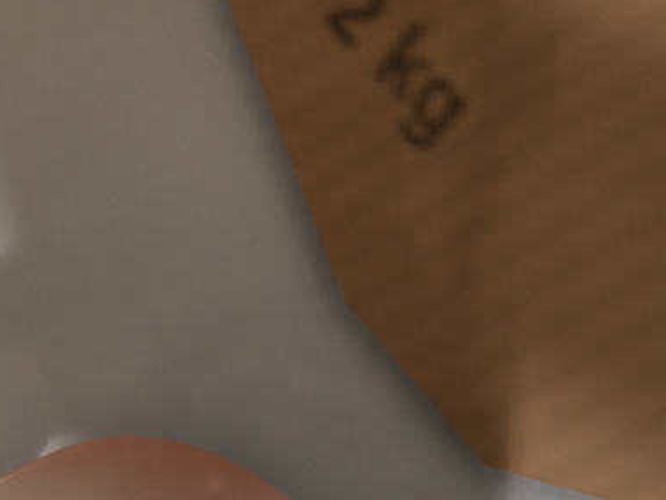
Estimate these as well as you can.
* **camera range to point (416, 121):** 0.215 metres
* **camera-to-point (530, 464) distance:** 0.209 metres
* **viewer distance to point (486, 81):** 0.210 metres
